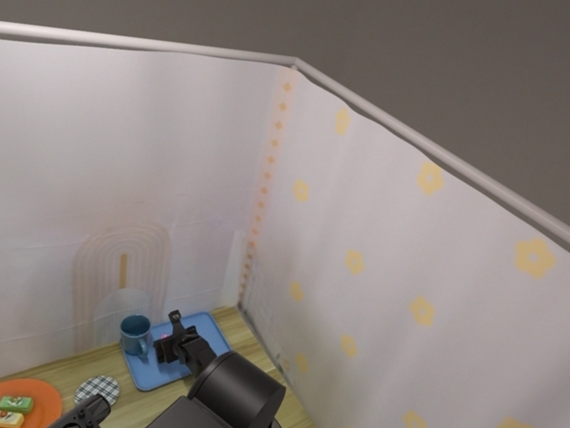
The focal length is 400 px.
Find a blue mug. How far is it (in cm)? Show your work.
Pixel: (136, 327)
Edge pixels: (131, 356), (137, 314)
Span in pixels = √((137 − 131)² + (356 − 314)²) = 42 px
Actual span ≈ 12.4 cm
Depth = focal length × actual span ÷ span in pixels = 400 × 12.4 ÷ 42 = 118.1 cm
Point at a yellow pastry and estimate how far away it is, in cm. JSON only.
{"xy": [15, 421], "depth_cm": 95.4}
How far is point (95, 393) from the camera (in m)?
1.083
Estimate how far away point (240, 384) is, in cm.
57.3
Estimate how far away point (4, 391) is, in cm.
101.9
